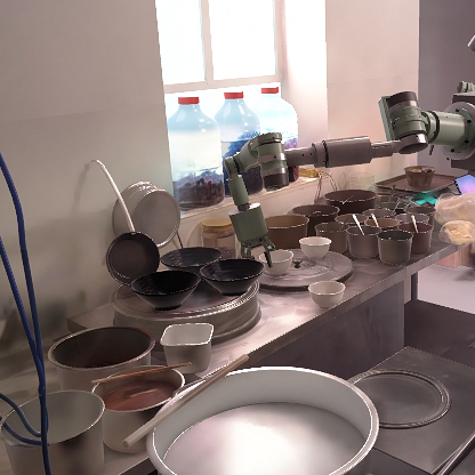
object width the white bowl at pixel column 321, row 294 (m) = 0.10
